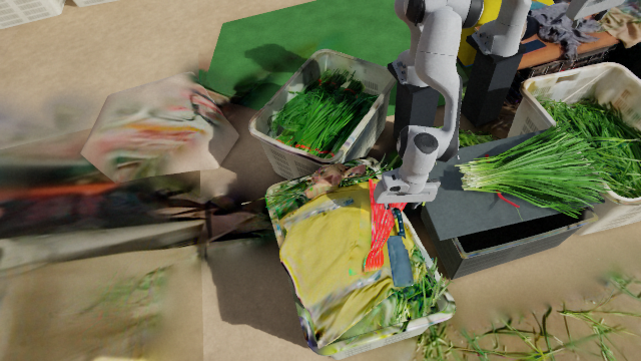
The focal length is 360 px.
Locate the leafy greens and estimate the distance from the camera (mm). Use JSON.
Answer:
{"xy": [418, 295], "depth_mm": 1100}

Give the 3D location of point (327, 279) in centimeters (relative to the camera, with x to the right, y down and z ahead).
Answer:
(2.0, 30.9, 111.8)

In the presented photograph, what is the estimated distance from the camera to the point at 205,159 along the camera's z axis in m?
1.936

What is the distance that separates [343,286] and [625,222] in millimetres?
1260

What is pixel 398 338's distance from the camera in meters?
1.296

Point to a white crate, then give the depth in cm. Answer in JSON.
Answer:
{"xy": [422, 323], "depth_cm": 105.0}

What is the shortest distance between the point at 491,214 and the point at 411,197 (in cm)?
36.9

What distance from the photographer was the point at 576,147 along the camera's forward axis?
1321 millimetres

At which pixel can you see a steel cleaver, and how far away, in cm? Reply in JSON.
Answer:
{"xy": [404, 273], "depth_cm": 113.1}

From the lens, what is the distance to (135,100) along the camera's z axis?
2153mm

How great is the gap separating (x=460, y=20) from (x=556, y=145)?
28.37 inches

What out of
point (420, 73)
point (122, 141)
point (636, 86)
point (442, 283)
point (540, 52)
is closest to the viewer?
point (420, 73)

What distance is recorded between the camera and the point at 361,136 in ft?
5.447

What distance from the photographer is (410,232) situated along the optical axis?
1.236 m

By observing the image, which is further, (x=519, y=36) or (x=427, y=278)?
(x=519, y=36)

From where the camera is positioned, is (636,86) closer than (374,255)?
No

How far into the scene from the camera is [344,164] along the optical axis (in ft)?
4.698

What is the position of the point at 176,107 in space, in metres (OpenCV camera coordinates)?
(-0.837, -0.423, 2.081)

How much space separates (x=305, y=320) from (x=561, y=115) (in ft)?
4.779

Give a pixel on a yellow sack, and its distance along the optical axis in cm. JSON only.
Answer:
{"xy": [311, 254], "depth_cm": 117.0}

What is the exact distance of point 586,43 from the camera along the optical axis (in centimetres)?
182.3
